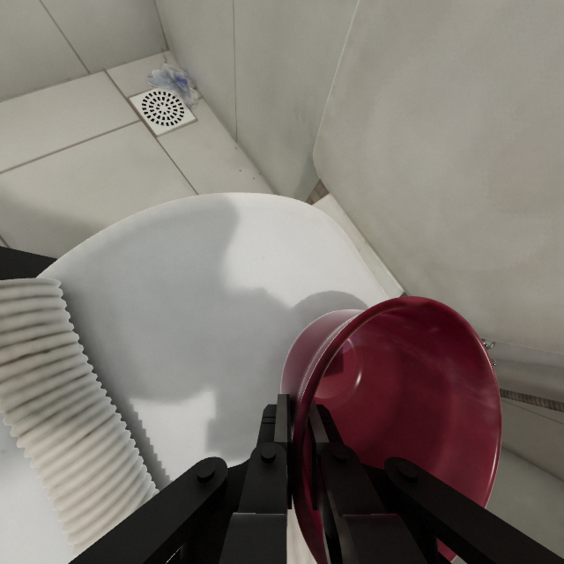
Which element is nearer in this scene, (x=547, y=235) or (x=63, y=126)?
(x=547, y=235)

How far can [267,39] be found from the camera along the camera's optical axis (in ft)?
1.105

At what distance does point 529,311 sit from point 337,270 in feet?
0.562

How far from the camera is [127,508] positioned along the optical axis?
0.118 m

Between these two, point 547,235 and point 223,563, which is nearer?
point 223,563

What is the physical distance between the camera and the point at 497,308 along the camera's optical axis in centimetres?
17.9

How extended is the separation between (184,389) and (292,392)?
0.121 meters

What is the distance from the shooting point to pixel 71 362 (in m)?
0.128

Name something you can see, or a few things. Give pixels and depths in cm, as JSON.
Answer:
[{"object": "crumpled wrapper", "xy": [178, 81], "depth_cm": 61.0}, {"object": "floor drain grate", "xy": [174, 113], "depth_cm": 60.8}]

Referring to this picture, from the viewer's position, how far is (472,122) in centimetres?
11.6

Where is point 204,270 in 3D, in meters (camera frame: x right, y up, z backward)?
(-0.079, 0.012, -0.180)

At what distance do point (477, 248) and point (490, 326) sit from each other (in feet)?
0.348

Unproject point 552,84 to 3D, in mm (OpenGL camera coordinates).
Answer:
(138, 101, -89)

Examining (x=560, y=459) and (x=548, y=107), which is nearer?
(x=548, y=107)

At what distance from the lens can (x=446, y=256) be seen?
7.24 inches

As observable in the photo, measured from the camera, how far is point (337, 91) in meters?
0.168

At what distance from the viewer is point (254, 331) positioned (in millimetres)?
181

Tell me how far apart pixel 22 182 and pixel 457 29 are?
0.931m
